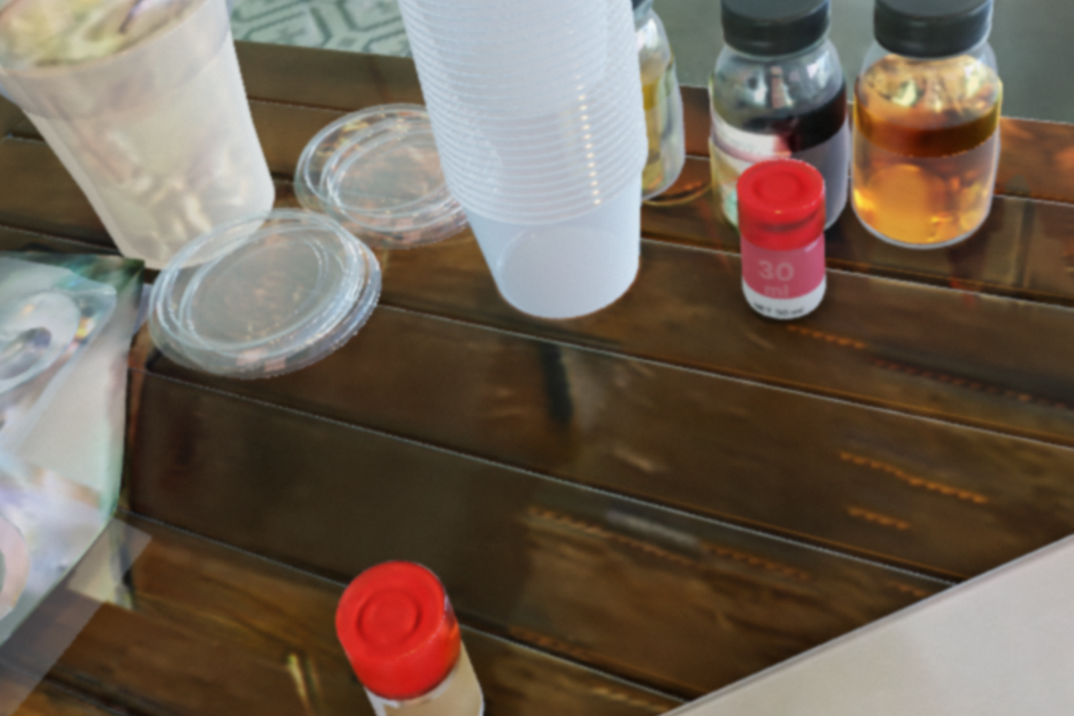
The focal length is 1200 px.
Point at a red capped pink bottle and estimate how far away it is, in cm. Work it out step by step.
Location: (795, 280)
Edges: (742, 277), (824, 274)
Apparent size = √((824 − 742)² + (277 − 274)²) = 82 px
Physical size ≈ 2.5 cm
Distance from the camera = focal length × physical size / apparent size = 1200 × 2.5 / 82 = 36.6 cm
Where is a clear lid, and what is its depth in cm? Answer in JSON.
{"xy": [364, 167], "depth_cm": 44.8}
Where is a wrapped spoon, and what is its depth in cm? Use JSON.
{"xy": [29, 561], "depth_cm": 33.9}
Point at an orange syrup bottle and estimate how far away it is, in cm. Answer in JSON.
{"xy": [947, 134], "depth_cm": 35.6}
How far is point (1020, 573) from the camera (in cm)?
28.1
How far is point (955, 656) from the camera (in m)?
0.269
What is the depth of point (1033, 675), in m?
0.263
